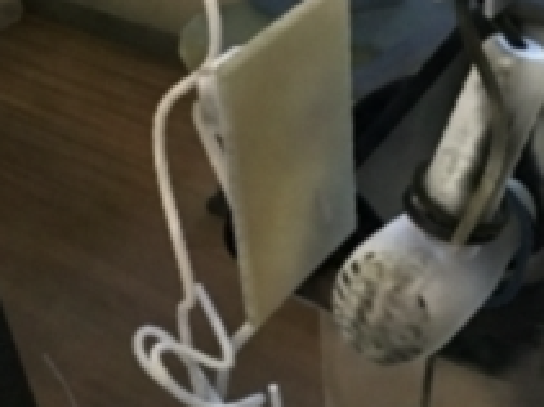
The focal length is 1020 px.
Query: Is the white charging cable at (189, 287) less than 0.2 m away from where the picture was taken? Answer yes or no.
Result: No.
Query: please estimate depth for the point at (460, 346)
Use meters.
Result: 0.911 m.
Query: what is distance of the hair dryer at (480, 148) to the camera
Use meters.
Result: 0.525 m.
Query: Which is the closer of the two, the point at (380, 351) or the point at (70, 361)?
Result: The point at (380, 351).
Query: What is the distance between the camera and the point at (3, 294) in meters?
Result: 1.842 m.
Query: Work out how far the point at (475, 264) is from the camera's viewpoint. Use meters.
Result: 0.572 m.
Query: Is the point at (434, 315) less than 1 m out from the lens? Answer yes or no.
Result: Yes.
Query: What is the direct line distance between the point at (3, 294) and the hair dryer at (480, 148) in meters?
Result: 1.457 m.
